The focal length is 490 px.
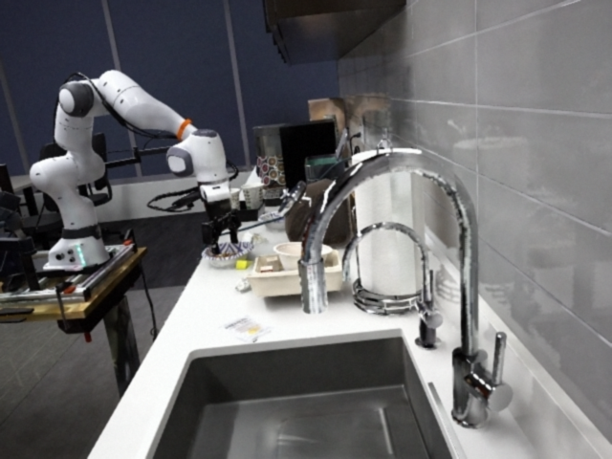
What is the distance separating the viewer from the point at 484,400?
60.6 centimetres

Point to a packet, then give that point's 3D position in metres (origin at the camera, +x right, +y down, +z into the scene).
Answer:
[257,327], at (-0.100, 0.202, 1.003)

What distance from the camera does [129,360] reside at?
1846mm

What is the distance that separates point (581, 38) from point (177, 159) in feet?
3.504

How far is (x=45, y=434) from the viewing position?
2.117 meters

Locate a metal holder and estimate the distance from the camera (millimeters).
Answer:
(360, 307), 1041 millimeters

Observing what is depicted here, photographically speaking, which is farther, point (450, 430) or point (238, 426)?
point (238, 426)

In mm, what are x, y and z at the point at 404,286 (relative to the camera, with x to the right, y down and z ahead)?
(199, 114, 977)

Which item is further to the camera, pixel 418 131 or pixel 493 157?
pixel 418 131

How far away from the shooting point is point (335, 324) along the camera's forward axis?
99.0cm

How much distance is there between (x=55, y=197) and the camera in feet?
5.401

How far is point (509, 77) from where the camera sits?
2.013 feet

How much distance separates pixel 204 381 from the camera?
3.205 ft

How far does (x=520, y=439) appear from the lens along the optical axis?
632 millimetres

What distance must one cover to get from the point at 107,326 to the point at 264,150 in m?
0.938

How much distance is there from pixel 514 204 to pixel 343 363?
492mm

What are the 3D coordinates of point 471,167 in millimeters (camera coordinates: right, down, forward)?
(269, -100, 789)

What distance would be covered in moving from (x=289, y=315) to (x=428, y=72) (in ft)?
1.913

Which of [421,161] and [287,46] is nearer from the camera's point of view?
[421,161]
